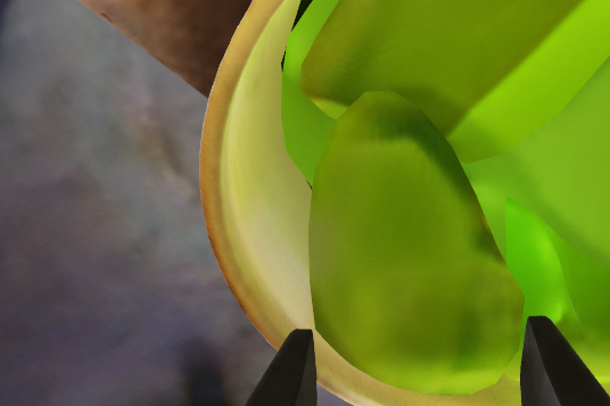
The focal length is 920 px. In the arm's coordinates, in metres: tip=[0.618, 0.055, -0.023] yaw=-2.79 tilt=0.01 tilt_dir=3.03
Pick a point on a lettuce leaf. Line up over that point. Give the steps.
Lettuce leaf: at (387, 312)
Going straight down, the gripper lands at: (415, 284)
Offset right in the picture ≈ -0.006 m
Offset up in the picture ≈ -0.006 m
Picture right, in the arm's axes = (cos(yaw), sin(yaw)) = (cos(-2.79), sin(-2.79)) = (-0.939, -0.344)
Picture up, in the arm's axes = (-sin(yaw), cos(yaw)) = (0.344, -0.939)
Move = offset right × picture right + offset up × picture up = -0.006 × (-0.939, -0.344) + (-0.006) × (0.344, -0.939) = (0.004, 0.008) m
New position = tip + move = (0.618, 0.055) + (0.004, 0.008) = (0.622, 0.063) m
Distance to move = √(0.004² + 0.008²) = 0.009 m
Lined up before moving (within 0.02 m)? 0.009 < 0.02, so yes
